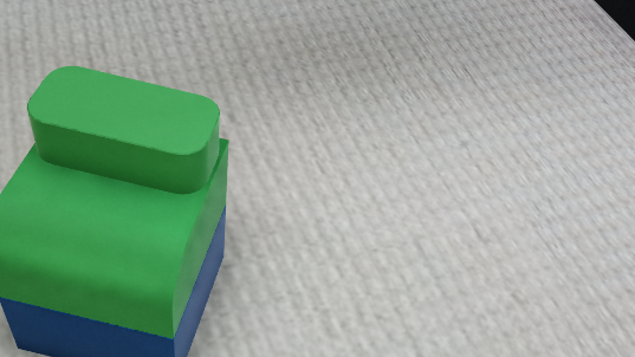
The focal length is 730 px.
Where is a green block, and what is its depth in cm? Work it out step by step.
Position in the image: (73, 247)
Edge pixels: (81, 316), (139, 80)
Apparent size = sqrt((139 - 81)^2 + (316 - 80)^2) = 243 px
Physical size: about 8.2 cm
Depth = focal length * physical size / apparent size = 730 * 8.2 / 243 = 24.6 cm
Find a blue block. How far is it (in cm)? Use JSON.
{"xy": [105, 352], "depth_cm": 26.8}
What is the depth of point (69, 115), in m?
0.24
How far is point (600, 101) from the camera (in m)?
0.43
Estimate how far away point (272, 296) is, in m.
0.31
